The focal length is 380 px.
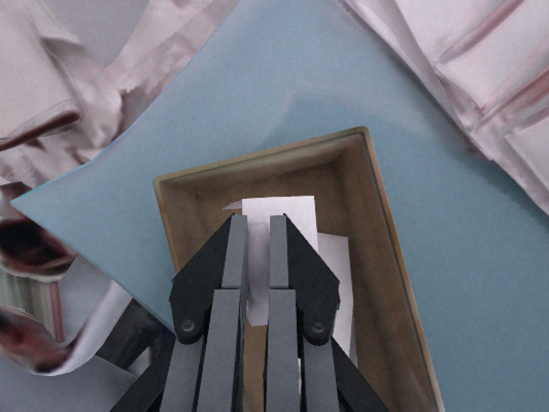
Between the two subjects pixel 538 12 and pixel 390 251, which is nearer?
pixel 390 251

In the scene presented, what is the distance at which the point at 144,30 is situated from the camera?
767 millimetres

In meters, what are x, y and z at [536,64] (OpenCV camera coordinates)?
(0.204, -0.110, 0.297)

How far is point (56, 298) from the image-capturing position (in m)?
0.61

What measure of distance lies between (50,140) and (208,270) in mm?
780

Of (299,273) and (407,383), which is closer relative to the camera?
(299,273)

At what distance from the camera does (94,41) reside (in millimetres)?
757

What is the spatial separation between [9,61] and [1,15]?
90 mm

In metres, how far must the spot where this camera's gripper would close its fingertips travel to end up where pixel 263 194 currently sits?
0.18

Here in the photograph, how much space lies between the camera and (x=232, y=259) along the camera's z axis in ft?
0.43

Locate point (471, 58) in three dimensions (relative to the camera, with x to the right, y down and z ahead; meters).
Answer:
(0.155, -0.116, 0.299)

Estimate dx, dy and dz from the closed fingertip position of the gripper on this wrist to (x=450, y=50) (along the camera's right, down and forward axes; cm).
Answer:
(14.4, -13.7, 14.1)

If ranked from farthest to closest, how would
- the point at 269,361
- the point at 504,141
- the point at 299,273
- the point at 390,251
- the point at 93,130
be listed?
the point at 93,130 > the point at 504,141 > the point at 390,251 > the point at 299,273 > the point at 269,361

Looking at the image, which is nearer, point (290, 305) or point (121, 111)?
point (290, 305)

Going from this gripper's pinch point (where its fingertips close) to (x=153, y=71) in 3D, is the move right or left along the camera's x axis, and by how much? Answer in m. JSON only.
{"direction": "left", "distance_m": 0.236}

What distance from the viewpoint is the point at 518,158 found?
1.026 feet

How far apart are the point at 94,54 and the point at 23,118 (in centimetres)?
18.5

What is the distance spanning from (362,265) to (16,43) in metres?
0.77

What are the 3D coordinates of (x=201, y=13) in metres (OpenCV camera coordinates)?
(-0.148, -0.387, 0.768)

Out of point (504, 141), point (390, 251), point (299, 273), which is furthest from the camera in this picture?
point (504, 141)

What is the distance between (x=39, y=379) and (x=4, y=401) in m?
0.08

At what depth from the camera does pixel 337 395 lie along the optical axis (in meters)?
0.10

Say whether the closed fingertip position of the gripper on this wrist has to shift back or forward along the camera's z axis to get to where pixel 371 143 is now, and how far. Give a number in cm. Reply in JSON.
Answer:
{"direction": "forward", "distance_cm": 7.1}

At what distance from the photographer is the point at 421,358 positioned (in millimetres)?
230

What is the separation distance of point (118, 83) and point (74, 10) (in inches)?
6.34

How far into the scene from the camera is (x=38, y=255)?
610 millimetres

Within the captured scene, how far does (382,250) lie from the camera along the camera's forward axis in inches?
9.99
